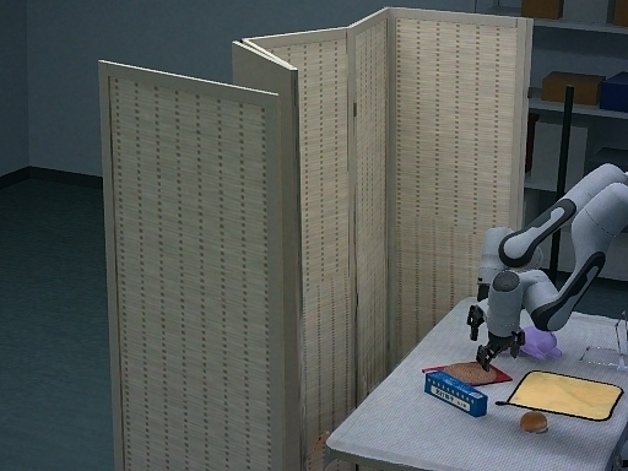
What is the distance between the camera and point (363, 179) in feet? Tell me briefly.
Close to 15.0 ft.
Which has the larger depth value, the blue carton box at pixel (451, 391) or point (523, 174)? Tell me briefly.
Point (523, 174) is more distant.
So how far is the blue carton box at pixel (451, 391) from point (276, 157) in feet? Tell me briefly.
That's roughly 3.4 ft.
How distant is the yellow towel at pixel (585, 396) from point (232, 198) in feet? Tell me briefly.
Around 4.3 ft, point to point.
